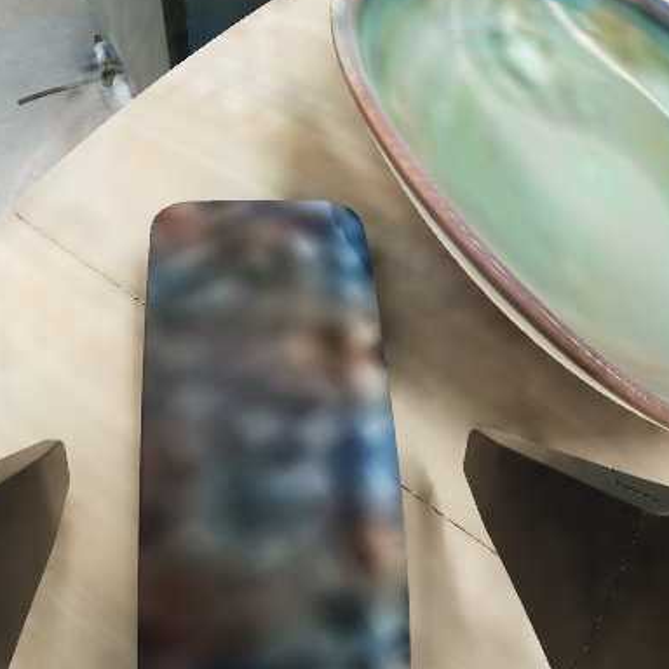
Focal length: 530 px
Relative to the camera, the spot at pixel (x=58, y=429) sits at a depth of 117 mm.
Relative to the camera, the spot at pixel (x=166, y=194) sits at a depth of 150 mm.
Relative to the camera, the spot at pixel (x=476, y=159) sits at a depth of 161 mm.
Relative to the camera, the spot at pixel (x=286, y=14) sits at a depth of 200 mm.
